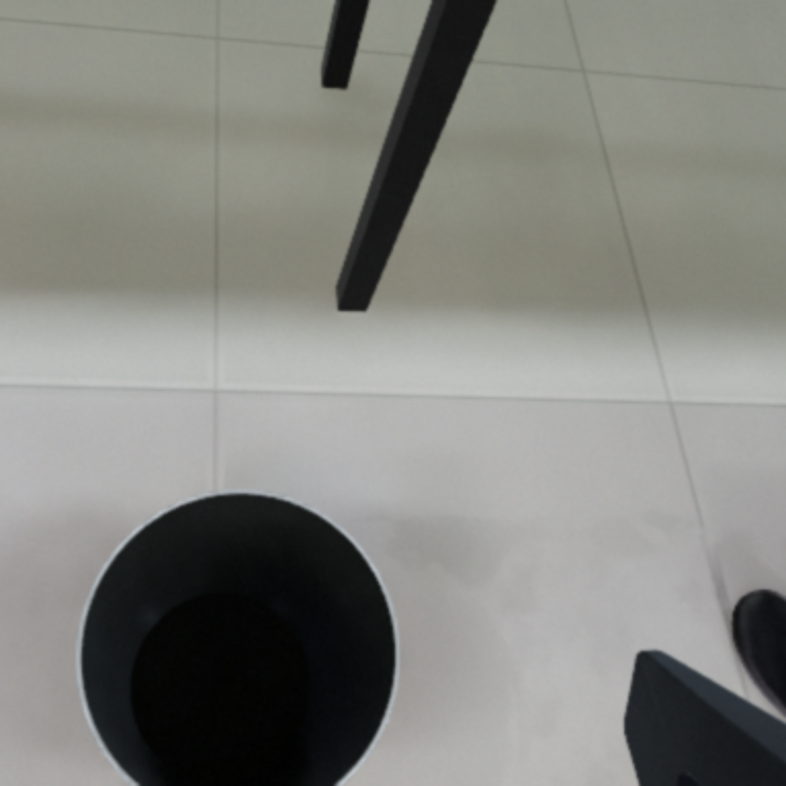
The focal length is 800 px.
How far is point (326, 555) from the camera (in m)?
0.69
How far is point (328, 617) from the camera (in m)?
0.77
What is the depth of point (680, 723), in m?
0.09
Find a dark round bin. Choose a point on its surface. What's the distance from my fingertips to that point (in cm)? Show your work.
Where the fingertips would meet: at (296, 698), depth ≈ 10.8 cm
Dark round bin: at (201, 690), depth ≈ 83.7 cm
Forward = object depth - fingertip depth = 83.7 - 10.8 = 72.9 cm
Right of the fingertips ≈ -10.1 cm
Down from the fingertips ≈ 26.9 cm
Total distance = √(forward² + right² + down²) = √(72.9² + (-10.1)² + 26.9²) = 78.4 cm
